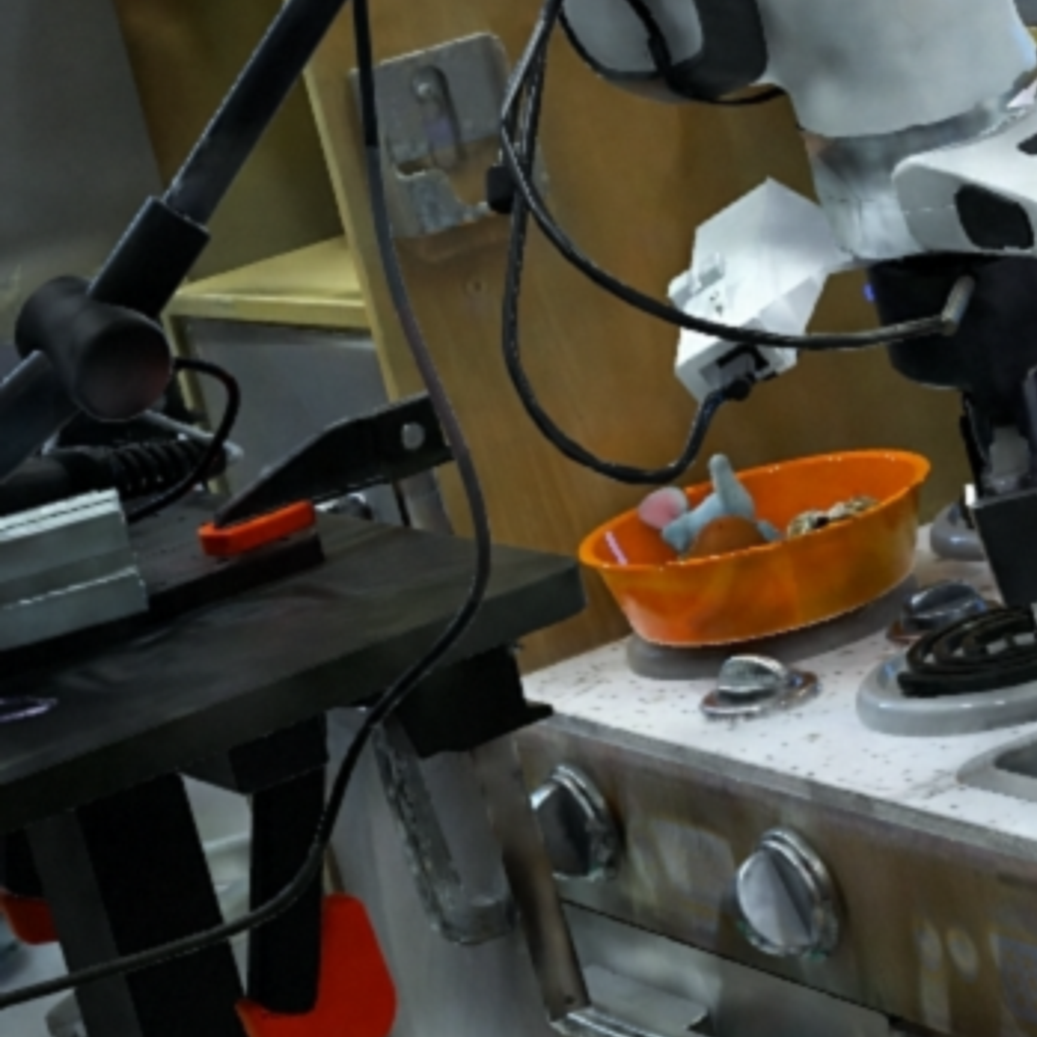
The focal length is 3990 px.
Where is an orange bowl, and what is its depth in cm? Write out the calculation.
Position in the image: (628, 560)
Edges: (609, 590), (917, 513)
Size in the image = √((917 - 609)² + (590 - 513)²) = 317 px
Physical size ≈ 13.7 cm
Depth = focal length · physical size / size in the image = 3990 · 13.7 / 317 = 172.4 cm
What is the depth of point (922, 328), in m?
1.34
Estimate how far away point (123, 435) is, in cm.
171.6
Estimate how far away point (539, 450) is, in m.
1.82
